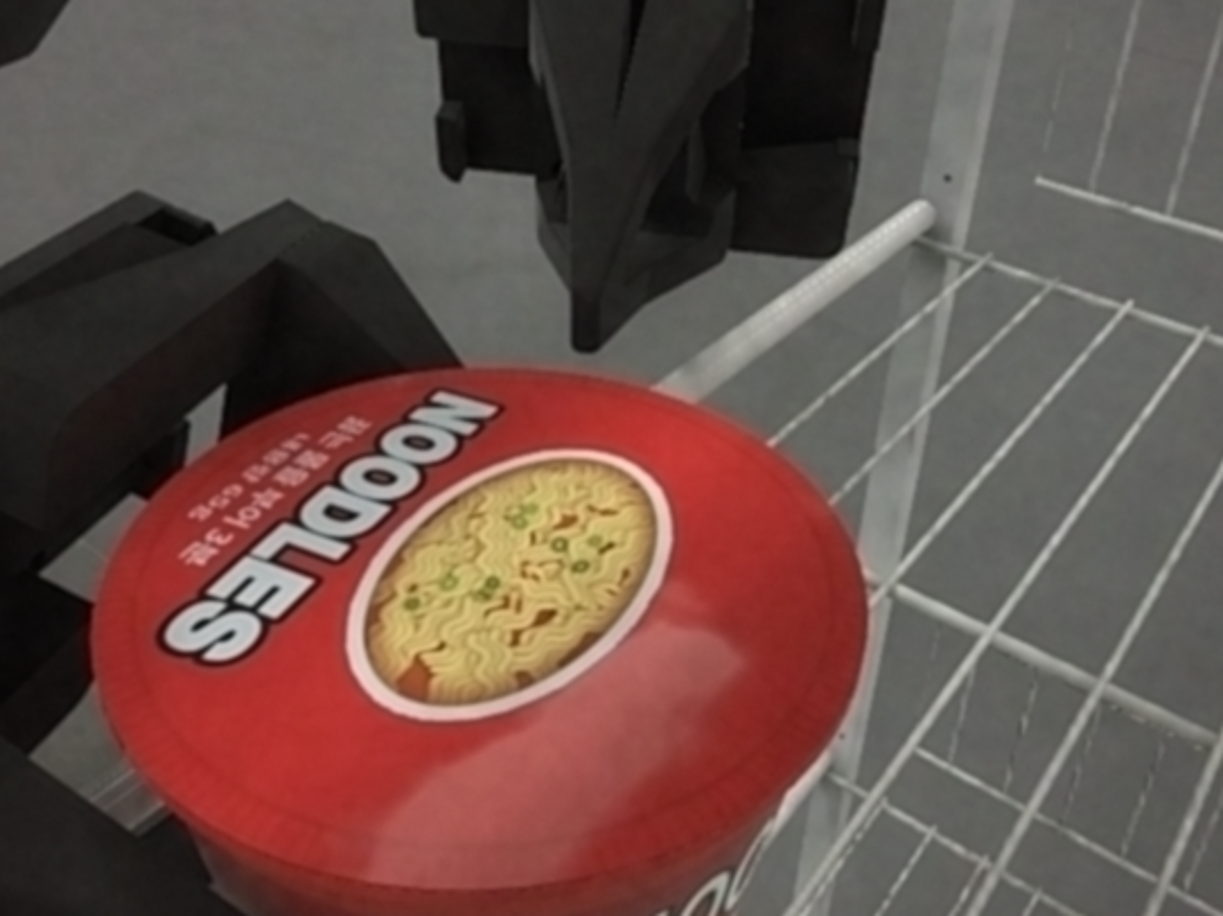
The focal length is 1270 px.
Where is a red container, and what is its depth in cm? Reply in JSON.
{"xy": [517, 571], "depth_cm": 15.7}
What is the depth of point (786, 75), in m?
0.29
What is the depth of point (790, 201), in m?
0.29
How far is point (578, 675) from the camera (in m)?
0.14
